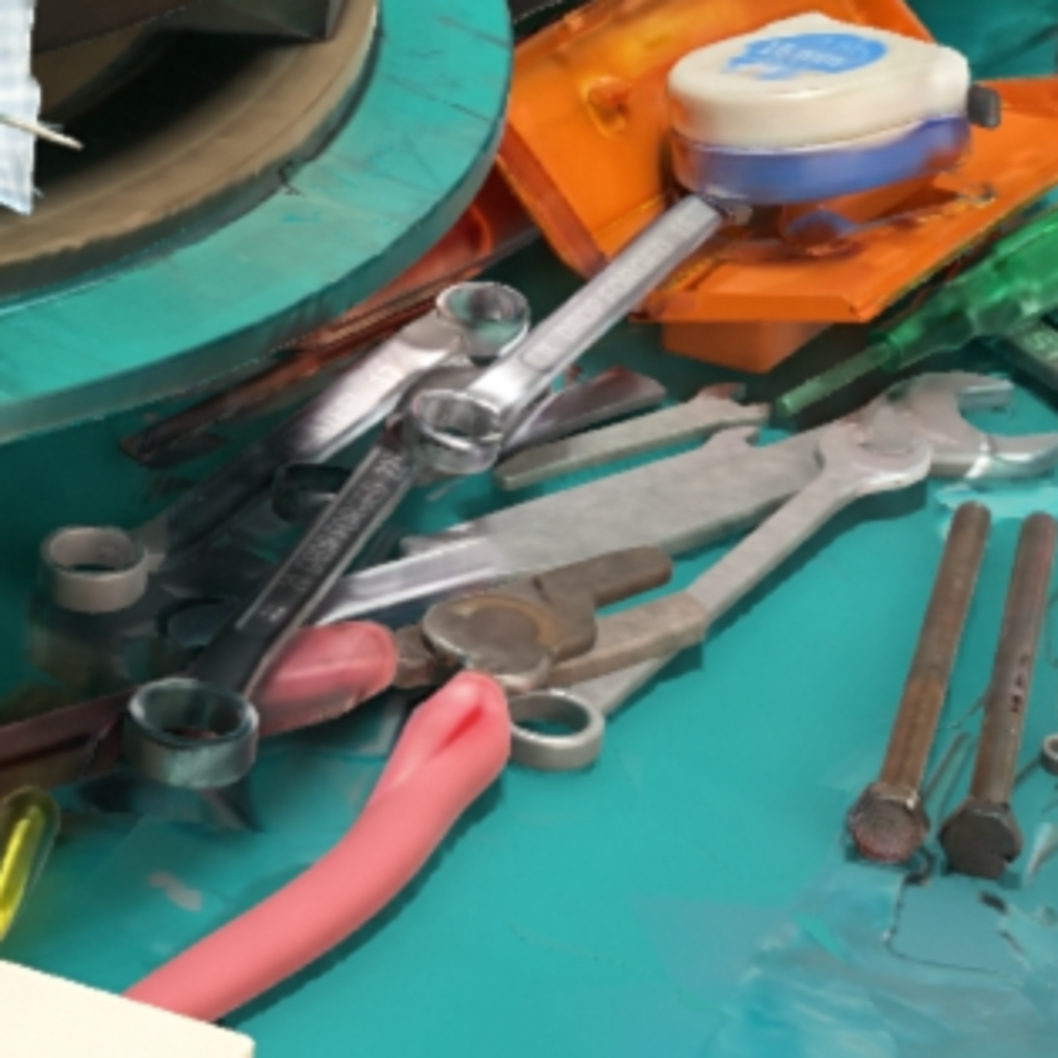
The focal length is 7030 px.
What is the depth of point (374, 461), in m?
1.561
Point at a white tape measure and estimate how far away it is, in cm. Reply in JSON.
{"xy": [817, 109], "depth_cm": 165.0}
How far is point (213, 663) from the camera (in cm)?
147.1
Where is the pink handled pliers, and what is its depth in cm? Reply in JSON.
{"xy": [354, 656], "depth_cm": 149.1}
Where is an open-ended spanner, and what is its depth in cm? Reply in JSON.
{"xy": [727, 579], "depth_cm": 155.5}
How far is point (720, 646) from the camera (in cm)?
154.5
